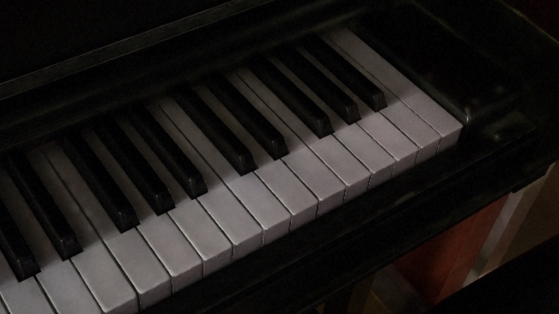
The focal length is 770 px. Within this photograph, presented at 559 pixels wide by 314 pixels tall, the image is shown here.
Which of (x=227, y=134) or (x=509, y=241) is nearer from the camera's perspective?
(x=227, y=134)

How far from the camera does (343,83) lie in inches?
24.55

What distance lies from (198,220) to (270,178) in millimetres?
63

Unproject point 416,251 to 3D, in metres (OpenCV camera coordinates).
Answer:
(0.221, 0.153, 1.251)

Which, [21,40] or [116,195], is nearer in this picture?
[21,40]

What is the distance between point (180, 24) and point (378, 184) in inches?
7.35

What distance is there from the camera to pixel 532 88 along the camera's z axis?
61.9 cm

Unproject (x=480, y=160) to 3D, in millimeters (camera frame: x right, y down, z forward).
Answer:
(156, 3, 604)

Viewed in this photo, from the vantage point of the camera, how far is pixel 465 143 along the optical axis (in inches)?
24.04

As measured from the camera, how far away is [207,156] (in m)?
0.556

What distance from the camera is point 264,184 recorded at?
0.544 meters

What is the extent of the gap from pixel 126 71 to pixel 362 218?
0.201 meters

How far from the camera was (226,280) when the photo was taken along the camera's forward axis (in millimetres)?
507

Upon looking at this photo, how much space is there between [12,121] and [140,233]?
118mm

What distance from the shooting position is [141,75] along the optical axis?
1.861 ft

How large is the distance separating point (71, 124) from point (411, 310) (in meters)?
0.871

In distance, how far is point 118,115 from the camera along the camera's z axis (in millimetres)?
572

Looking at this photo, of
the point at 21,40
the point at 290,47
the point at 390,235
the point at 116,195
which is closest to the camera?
the point at 21,40

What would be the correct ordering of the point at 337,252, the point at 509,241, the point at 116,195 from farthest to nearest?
the point at 509,241, the point at 337,252, the point at 116,195

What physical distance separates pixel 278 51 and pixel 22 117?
0.707 feet

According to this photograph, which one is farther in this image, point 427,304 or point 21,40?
point 427,304

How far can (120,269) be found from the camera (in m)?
0.492

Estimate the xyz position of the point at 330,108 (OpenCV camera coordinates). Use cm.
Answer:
(3.9, -3.8, 60.1)
